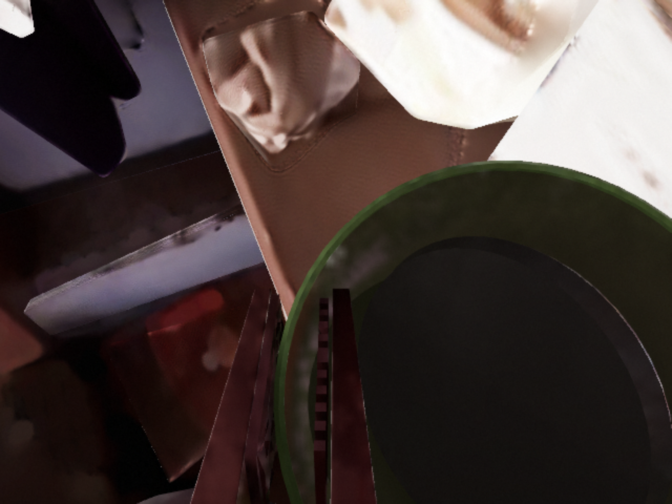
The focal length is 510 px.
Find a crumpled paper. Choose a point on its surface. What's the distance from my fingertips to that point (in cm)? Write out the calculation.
Where the fingertips would meet: pixel (303, 325), depth ≈ 12.6 cm
Crumpled paper: pixel (295, 59), depth ≈ 27.5 cm
Ahead = object depth - fingertip depth = 27.5 - 12.6 = 14.9 cm
Right of the fingertips ≈ -1.4 cm
Down from the fingertips ≈ -12.2 cm
Total distance = √(ahead² + right² + down²) = √(14.9² + (-1.4)² + (-12.2)²) = 19.3 cm
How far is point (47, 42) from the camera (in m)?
0.45
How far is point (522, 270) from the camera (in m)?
0.12
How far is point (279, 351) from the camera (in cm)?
10.4
